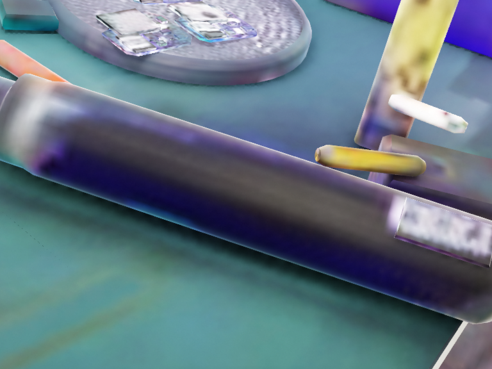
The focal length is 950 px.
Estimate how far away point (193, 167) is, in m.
0.283
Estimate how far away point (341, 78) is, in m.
0.413
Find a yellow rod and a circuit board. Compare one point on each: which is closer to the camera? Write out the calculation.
Yellow rod: at (380, 165), depth ~ 29.6 cm
Circuit board: at (212, 22), depth ~ 40.4 cm
Comparison: 29.6 < 40.4
Answer: yellow rod
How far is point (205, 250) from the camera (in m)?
0.296
